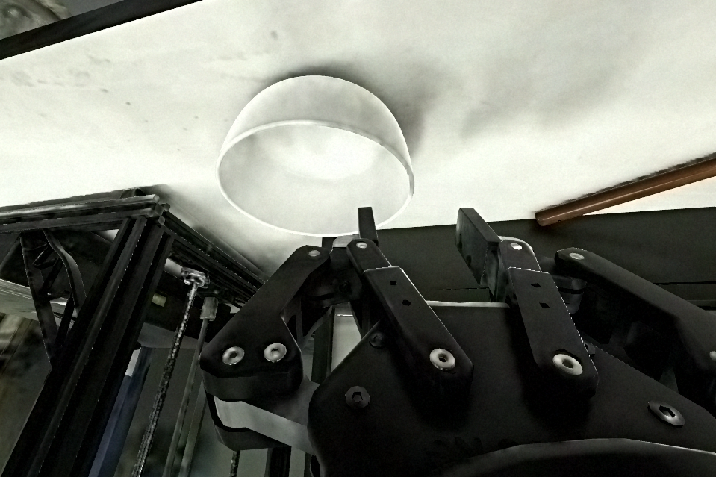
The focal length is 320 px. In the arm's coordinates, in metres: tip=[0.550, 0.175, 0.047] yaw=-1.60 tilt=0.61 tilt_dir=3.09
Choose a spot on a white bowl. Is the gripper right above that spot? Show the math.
White bowl: at (289, 162)
Where the gripper would land: (408, 179)
Error right in the picture: about -0.080 m
Error up in the picture: about -0.034 m, ignoring height (the point only appears above the landing spot because of the viewpoint)
Picture right, in the arm's axes = (cos(yaw), sin(yaw)) = (cos(-1.60), sin(-1.60)) = (-0.029, -1.000)
Picture up, in the arm's axes = (-sin(yaw), cos(yaw)) = (1.000, -0.029)
Move = error right * picture right + error up * picture up = -0.080 * (-0.029, -1.000) + (-0.034) * (1.000, -0.029) = (-0.032, 0.081) m
Goal = tip + move = (0.550, 0.175) + (-0.032, 0.081) = (0.518, 0.256) m
Length of the move = sqrt((-0.032)^2 + 0.081^2) = 0.087 m
Lined up (within 0.02 m)? 0.087 >= 0.02, so no
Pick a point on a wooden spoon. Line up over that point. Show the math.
Wooden spoon: at (591, 204)
Where the gripper would land: (408, 179)
Error right in the picture: about 0.160 m
Error up in the picture: about -0.076 m
Picture right, in the arm's axes = (cos(yaw), sin(yaw)) = (cos(-1.60), sin(-1.60)) = (-0.029, -1.000)
Picture up, in the arm's axes = (-sin(yaw), cos(yaw)) = (1.000, -0.029)
Move = error right * picture right + error up * picture up = 0.160 * (-0.029, -1.000) + (-0.076) * (1.000, -0.029) = (-0.081, -0.158) m
Goal = tip + move = (0.550, 0.175) + (-0.081, -0.158) = (0.469, 0.017) m
Length of the move = sqrt((-0.081)^2 + (-0.158)^2) = 0.178 m
Lined up before the move (within 0.02 m)? 0.178 >= 0.02, so no
